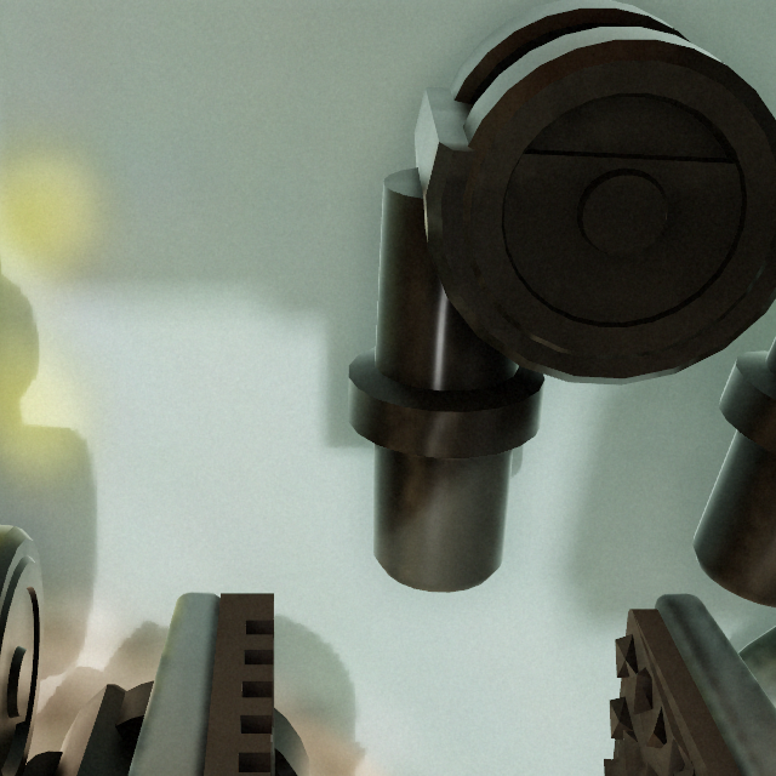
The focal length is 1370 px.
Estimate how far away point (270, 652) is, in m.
0.095
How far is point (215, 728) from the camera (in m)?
0.086
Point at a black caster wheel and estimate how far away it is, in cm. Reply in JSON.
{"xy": [605, 140], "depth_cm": 11.2}
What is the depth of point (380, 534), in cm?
13.8
